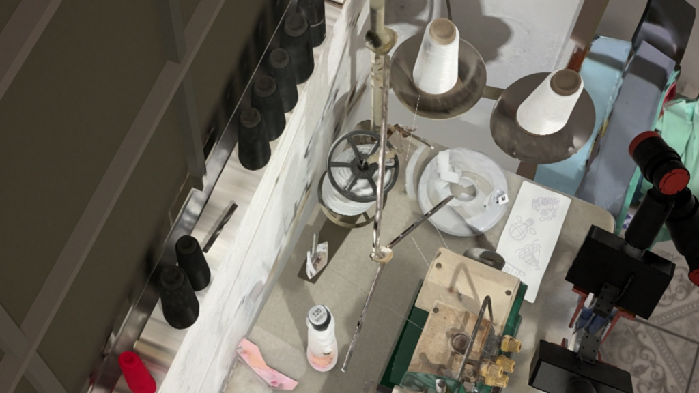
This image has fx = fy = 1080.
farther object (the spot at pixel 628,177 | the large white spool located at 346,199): spot at pixel 628,177
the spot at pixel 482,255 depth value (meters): 1.8
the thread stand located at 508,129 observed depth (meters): 1.6
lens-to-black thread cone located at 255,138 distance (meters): 1.4
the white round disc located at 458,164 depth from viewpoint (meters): 2.0
